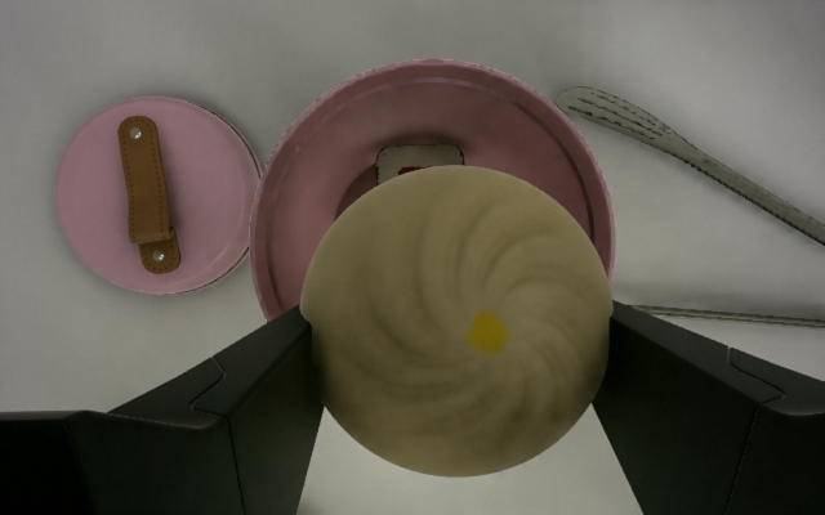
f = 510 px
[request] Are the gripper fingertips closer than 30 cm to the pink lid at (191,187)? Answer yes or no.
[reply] Yes.
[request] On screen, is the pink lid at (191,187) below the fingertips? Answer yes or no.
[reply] No.
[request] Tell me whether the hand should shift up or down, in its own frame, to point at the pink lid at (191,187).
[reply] Down.
